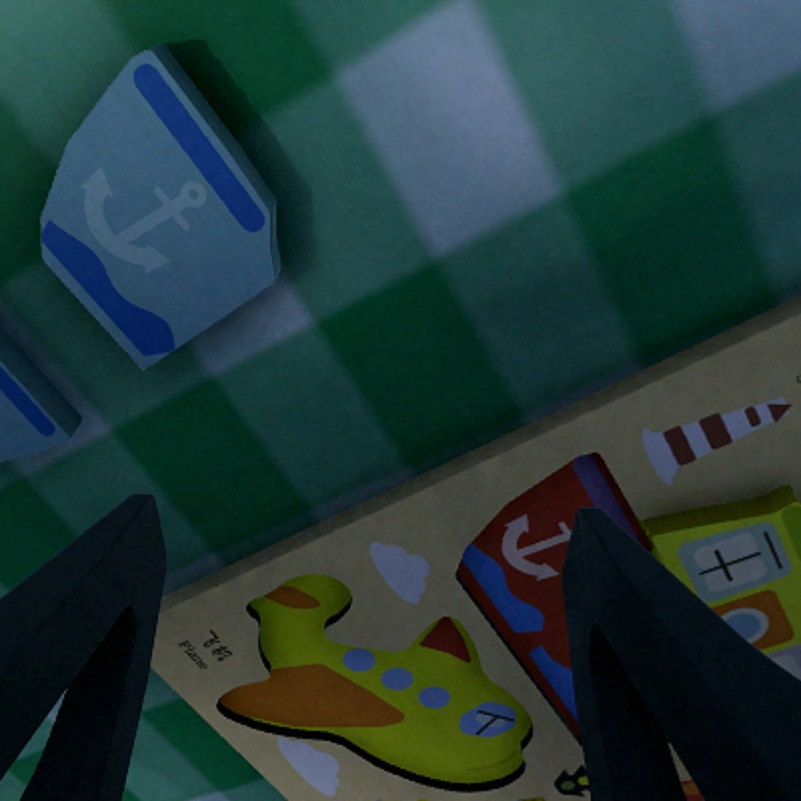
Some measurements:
<question>does the gripper need to shift right to line up with the surface at (429, 315)
(A) No
(B) Yes</question>
<answer>(B) Yes</answer>
<question>Estimate how far the surface at (743, 423) sits to the left or right of the gripper tips.
(A) 73 millimetres to the left
(B) 73 millimetres to the right</question>
<answer>(B) 73 millimetres to the right</answer>
<question>how far is the surface at (367, 587) away from the gripper tips
(A) 42 millimetres
(B) 74 millimetres</question>
<answer>(B) 74 millimetres</answer>
<question>Would the surface at (743, 423) remain out ahead of the end effector after it moves 70 millimetres forward?
(A) Yes
(B) No</question>
<answer>(B) No</answer>
<question>Project the fingertip-to-surface at (429, 315) vector onto the approach axis: how long is it?
(A) 168 millimetres
(B) 294 millimetres
(C) 55 millimetres
(D) 96 millimetres</question>
<answer>(C) 55 millimetres</answer>
